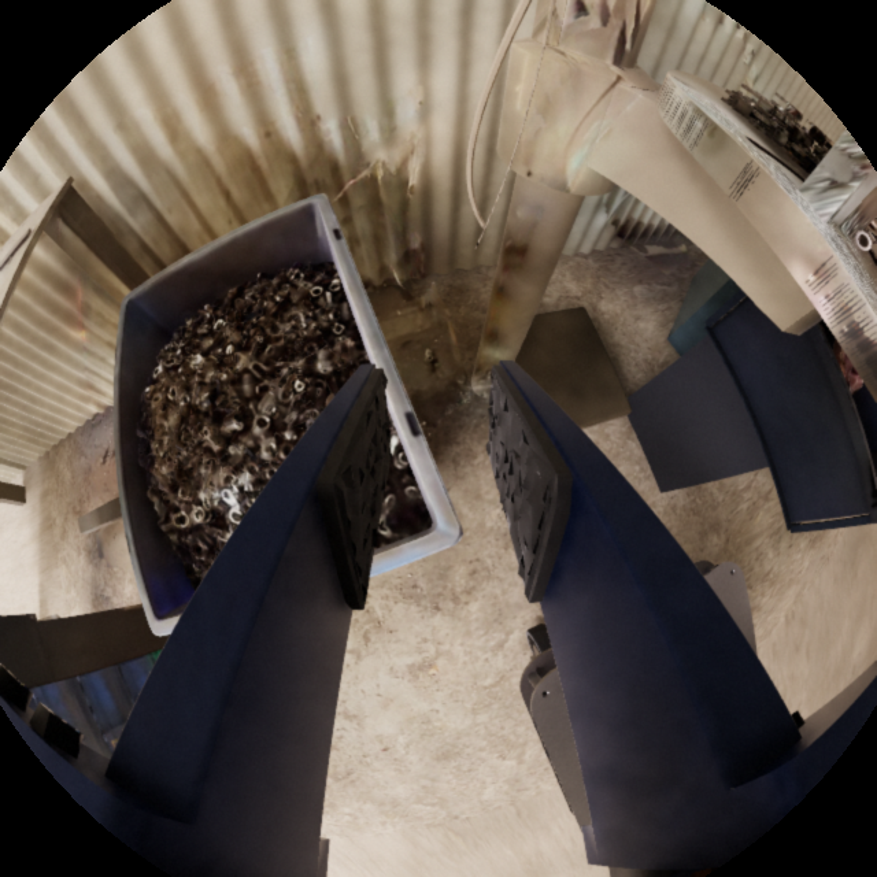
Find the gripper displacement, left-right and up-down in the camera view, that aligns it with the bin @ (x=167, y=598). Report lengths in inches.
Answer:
Left 10.2 inches, then down 8.4 inches
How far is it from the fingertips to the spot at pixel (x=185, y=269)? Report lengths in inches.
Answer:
17.3 inches
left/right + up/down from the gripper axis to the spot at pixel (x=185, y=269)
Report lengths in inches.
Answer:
Left 12.0 inches, then up 2.9 inches
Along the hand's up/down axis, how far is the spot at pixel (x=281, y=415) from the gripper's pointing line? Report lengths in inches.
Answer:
Down 3.4 inches
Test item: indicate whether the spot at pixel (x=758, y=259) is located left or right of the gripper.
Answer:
Right
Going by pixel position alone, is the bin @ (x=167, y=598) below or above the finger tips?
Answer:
Below
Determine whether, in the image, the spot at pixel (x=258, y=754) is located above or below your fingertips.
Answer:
Below
